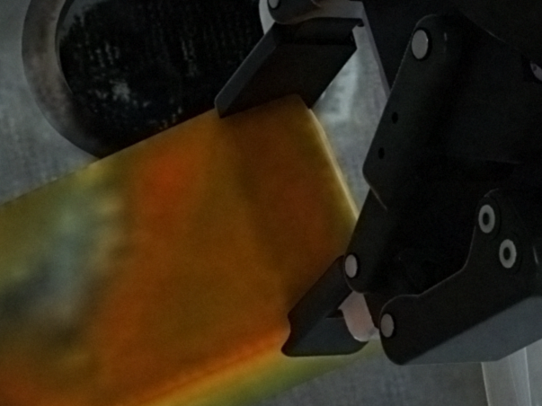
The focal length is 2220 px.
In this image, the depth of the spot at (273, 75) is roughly 52 cm.
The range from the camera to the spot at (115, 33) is 74 cm.
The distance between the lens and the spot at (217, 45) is 74 cm.
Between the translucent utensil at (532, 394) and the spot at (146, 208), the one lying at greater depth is the translucent utensil at (532, 394).
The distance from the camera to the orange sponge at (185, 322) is 52 cm.
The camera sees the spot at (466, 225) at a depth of 47 cm.
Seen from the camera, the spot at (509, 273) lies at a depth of 43 cm.
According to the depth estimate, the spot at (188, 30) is 74 cm from the camera.
